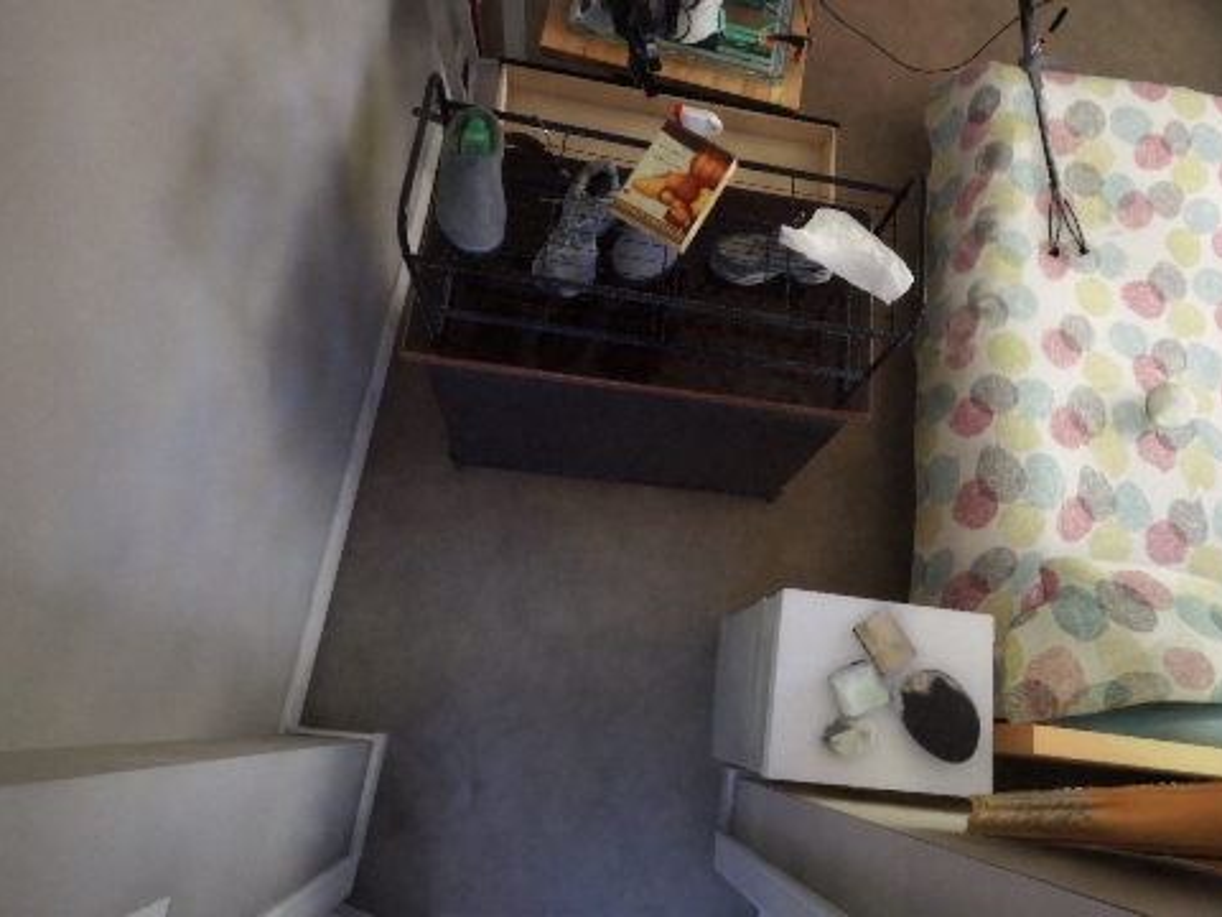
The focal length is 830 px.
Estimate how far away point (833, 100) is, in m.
2.901
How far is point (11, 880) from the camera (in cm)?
68.6
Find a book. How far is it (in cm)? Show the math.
Location: (653, 207)
Edges: (639, 163), (709, 207)
Apparent size = √((709 − 639)² + (207 − 163)²) = 83 px
Physical size ≈ 13.6 cm
Depth = focal length × physical size / apparent size = 830 × 13.6 / 83 = 136.0 cm
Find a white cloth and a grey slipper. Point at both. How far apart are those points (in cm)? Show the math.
White cloth: pixel (879, 263), depth ≈ 139.1 cm
Grey slipper: pixel (469, 197), depth ≈ 122.7 cm
Offset in the image plane ≈ 64.3 cm
Depth offset = 139.1 − 122.7 = 16.4 cm
Distance = √(offset in the image plane² + depth offset²) = √(64.3² + 16.4²) = 66.4 cm
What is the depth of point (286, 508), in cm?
176.6
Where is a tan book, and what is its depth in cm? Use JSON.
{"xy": [887, 630], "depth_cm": 165.1}
